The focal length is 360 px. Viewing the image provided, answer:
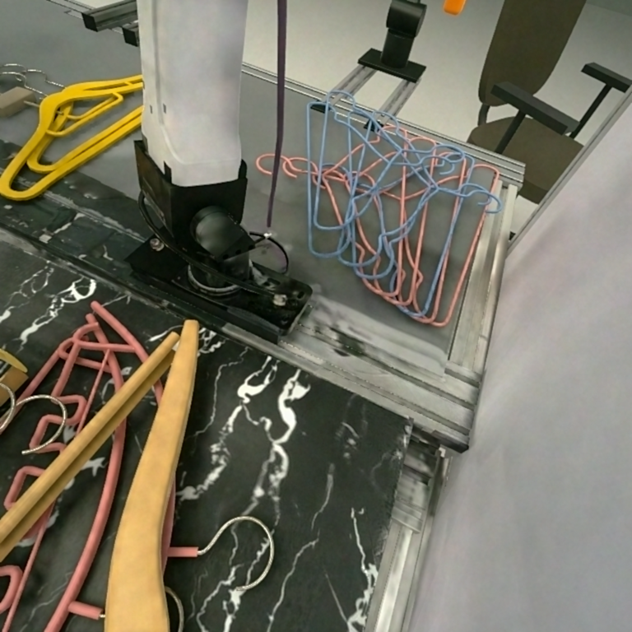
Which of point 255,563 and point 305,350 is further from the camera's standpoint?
point 305,350

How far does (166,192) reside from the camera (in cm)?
26.1

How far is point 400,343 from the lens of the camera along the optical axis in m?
0.412

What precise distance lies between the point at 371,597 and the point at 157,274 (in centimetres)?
35.2

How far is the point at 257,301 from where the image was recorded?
0.386 metres

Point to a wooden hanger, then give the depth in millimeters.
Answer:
(154, 472), 260 millimeters

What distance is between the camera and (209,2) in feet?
0.644

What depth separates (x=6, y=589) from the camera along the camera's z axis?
0.806ft

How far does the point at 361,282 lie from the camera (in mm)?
457

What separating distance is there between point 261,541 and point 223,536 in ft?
0.097

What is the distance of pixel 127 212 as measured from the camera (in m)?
0.467

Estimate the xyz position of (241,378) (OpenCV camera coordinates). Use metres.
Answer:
(-0.074, 0.062, 0.359)

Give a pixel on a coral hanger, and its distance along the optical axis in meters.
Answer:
(76,419), 0.297 meters

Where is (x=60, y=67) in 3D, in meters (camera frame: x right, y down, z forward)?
(-0.463, -0.452, 0.657)

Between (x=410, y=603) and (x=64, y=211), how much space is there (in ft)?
1.879

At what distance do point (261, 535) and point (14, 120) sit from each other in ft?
2.216

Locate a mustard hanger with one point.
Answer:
(45, 123)

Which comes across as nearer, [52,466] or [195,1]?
[195,1]

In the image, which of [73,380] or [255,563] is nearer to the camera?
[255,563]

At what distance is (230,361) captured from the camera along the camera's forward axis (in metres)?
0.368
